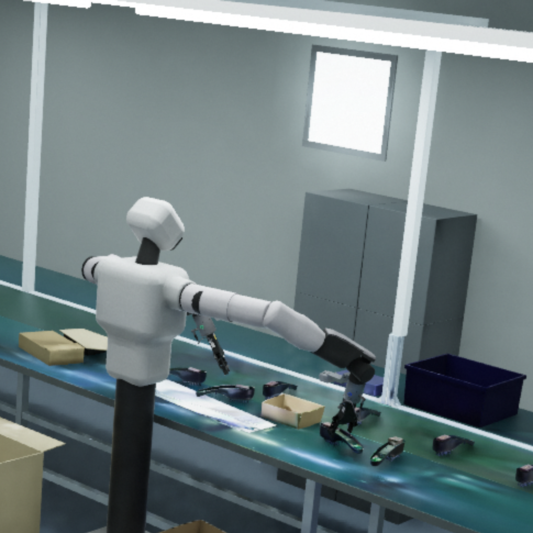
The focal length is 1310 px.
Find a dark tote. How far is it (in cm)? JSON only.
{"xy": [451, 387], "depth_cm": 465.1}
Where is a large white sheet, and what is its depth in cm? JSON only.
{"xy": [175, 391], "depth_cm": 464.4}
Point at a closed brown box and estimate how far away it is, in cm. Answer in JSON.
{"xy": [41, 342], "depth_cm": 489.6}
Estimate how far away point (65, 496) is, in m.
5.60
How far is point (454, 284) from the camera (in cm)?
556.9
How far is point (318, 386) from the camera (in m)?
4.92
